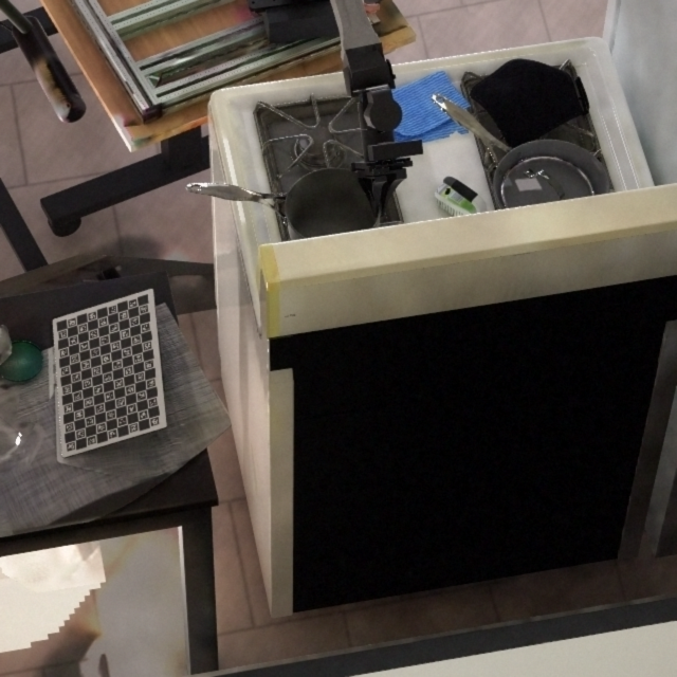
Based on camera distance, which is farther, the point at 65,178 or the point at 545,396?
the point at 65,178

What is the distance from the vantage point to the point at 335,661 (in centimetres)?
501.1

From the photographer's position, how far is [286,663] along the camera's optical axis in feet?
16.331

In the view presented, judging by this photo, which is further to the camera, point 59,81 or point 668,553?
point 668,553

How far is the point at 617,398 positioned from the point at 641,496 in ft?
1.260

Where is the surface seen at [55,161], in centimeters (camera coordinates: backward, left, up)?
(-580.0, 64.3, 40.3)

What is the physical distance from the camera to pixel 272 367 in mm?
4382

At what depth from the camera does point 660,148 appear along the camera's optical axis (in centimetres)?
467.0

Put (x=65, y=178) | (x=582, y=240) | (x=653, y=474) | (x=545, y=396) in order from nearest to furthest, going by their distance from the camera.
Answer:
(x=582, y=240), (x=545, y=396), (x=653, y=474), (x=65, y=178)

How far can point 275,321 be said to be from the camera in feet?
14.037

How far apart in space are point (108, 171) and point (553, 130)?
4.587 feet

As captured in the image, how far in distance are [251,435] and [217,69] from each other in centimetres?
70.6

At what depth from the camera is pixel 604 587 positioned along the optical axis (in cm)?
520.0

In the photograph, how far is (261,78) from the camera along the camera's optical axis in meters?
4.905

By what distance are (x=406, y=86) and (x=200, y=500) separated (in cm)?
89.6

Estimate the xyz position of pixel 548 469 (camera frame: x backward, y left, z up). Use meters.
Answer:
(-4.860, -0.400, -0.249)

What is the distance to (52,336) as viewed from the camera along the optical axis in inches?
182.12
